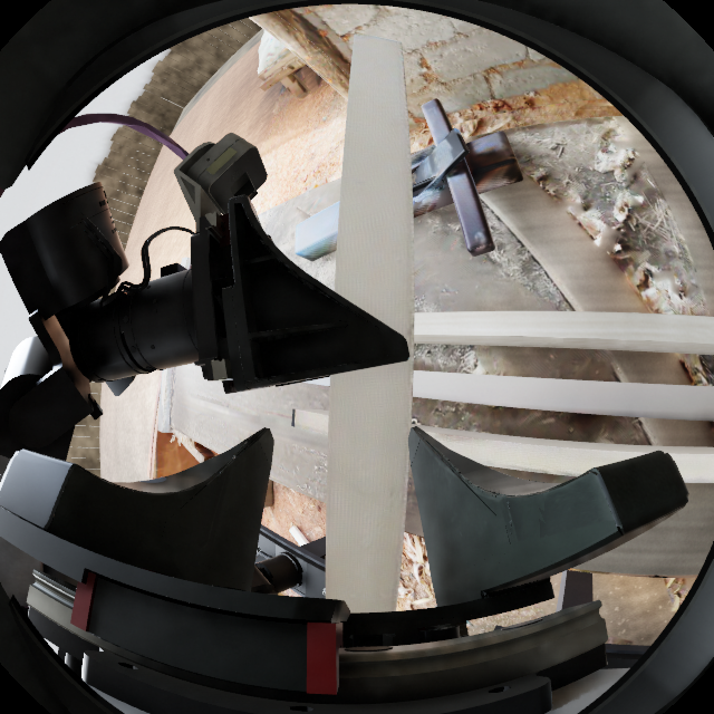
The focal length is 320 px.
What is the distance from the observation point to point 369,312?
0.560 ft

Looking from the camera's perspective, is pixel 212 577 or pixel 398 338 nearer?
pixel 212 577

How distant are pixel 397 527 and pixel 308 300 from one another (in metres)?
0.13

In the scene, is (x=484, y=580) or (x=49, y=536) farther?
(x=484, y=580)

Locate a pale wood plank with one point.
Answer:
(517, 325)

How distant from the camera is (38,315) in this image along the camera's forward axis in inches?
4.53

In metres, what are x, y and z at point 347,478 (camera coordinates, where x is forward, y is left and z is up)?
(0.165, 0.005, -0.065)

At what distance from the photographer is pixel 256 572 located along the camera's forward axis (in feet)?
1.26

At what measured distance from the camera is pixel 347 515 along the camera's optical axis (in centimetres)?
16.4

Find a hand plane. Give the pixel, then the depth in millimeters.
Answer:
[494,167], 313 millimeters

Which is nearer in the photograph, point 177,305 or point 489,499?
point 489,499

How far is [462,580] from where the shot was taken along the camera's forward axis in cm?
7.4

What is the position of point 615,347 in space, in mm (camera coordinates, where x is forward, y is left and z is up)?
(242, -248, 9)

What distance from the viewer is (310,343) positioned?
0.529ft

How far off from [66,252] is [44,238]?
17mm

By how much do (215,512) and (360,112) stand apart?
23.9 cm

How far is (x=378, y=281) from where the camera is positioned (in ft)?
0.56

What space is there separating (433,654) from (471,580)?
0.06 metres

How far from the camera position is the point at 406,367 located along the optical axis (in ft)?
0.56
